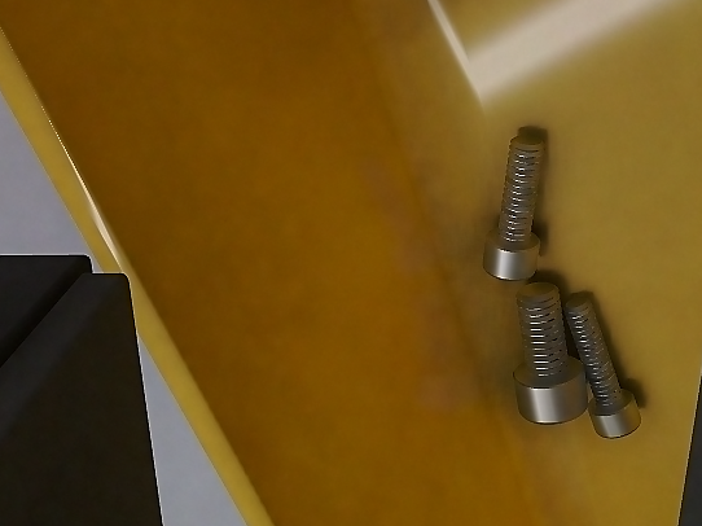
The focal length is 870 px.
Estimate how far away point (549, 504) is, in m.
0.179
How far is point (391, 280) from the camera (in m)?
0.138
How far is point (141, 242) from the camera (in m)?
0.102
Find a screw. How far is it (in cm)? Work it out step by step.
Location: (509, 257)
Edge pixels: (506, 281), (530, 134)
Apparent size = √((530 - 506)² + (281 - 134)²) = 149 px
True size ≈ 2.4 cm
Depth = focal length × true size / apparent size = 870 × 2.4 / 149 = 14.0 cm
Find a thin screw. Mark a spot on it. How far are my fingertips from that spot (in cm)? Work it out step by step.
Where the fingertips would meet: at (420, 428), depth ≈ 6.7 cm
Thin screw: at (611, 419), depth ≈ 15.3 cm
Forward = object depth - fingertip depth = 15.3 - 6.7 = 8.6 cm
Right of the fingertips ≈ 3.8 cm
Down from the fingertips ≈ 1.0 cm
Total distance = √(forward² + right² + down²) = √(8.6² + 3.8² + 1.0²) = 9.5 cm
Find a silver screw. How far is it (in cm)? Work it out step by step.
Location: (552, 371)
Edge pixels: (535, 282), (556, 424)
Apparent size = √((556 - 535)² + (424 - 282)²) = 144 px
True size ≈ 2.5 cm
Depth = focal length × true size / apparent size = 870 × 2.5 / 144 = 15.1 cm
